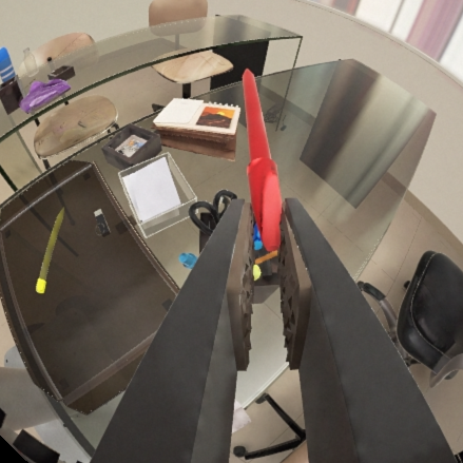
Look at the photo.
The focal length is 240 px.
### Q: fingertip offset to the large rectangular tray seen at column 126, row 282 in gripper frame? (Unit: metres) A rough figure will do.
0.18 left, 0.15 down and 0.15 forward

### how do i move the hand so it points straight at the red pen seen at column 251, row 100, left/right and up/down
(Unit: metres) A rough figure will do.
0.01 left and 0.05 up

### How much do the fingers need to go left or right to get in line with the black scissors seen at column 212, row 208? (Unit: metres) A rough figure will do.
0.05 left

### Could you work out how far sideways the hand must move to line up with the desk calendar seen at column 178, row 126? (Unit: metres) A rough figure will do.
0.15 left

### Give the lateral move that would center the gripper on the dark paper clip box seen at column 143, row 154. (Unit: metres) A rough figure will do.
0.20 left

### Am I supposed to move up or down in my camera frame to point at the desk calendar seen at column 178, row 126?
up

